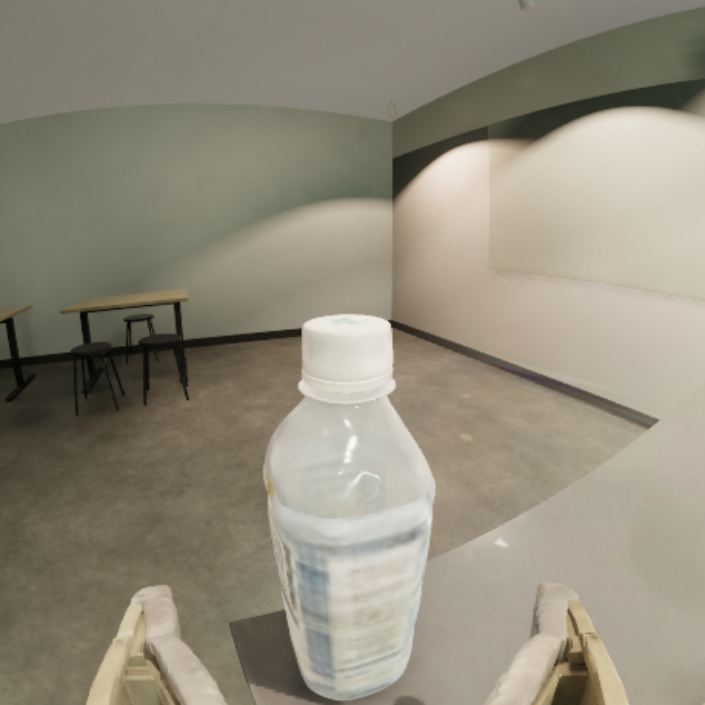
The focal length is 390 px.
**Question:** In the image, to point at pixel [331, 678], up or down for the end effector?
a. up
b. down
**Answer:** b.

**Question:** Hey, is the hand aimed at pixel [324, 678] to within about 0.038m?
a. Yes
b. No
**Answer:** b.

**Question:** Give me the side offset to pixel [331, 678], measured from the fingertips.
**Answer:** Left: 0.012m.

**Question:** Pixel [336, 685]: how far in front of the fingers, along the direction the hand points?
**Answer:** 0.019m.

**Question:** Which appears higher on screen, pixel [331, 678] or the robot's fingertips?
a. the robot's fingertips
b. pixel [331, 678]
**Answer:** a.

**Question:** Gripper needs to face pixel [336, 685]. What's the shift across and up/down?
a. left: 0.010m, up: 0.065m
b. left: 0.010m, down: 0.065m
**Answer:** b.

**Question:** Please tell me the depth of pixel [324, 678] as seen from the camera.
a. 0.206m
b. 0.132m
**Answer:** b.

